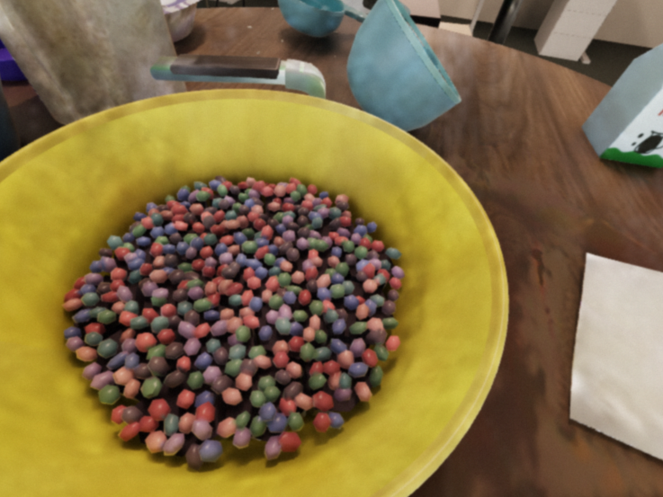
Q: hey which is further back, the scrub brush at <309, 82> or the surface at <176, 454>
1: the surface at <176, 454> 2: the scrub brush at <309, 82>
A: 2
Q: If I'm looking through this camera, how far away is the small pellet at <329, 384>?
1: 2.3 in 2: 3.9 in
A: 2
Q: Would you say the surface at <35, 474> or the surface at <358, 306> is farther from the camera?
1: the surface at <35, 474> 2: the surface at <358, 306>
A: 2
Q: What distance is there between the small pellet at <329, 384> and the scrub brush at <309, 82>?
1: 19.8 in 2: 6.6 in 3: 9.5 in 4: 13.7 in
A: 2
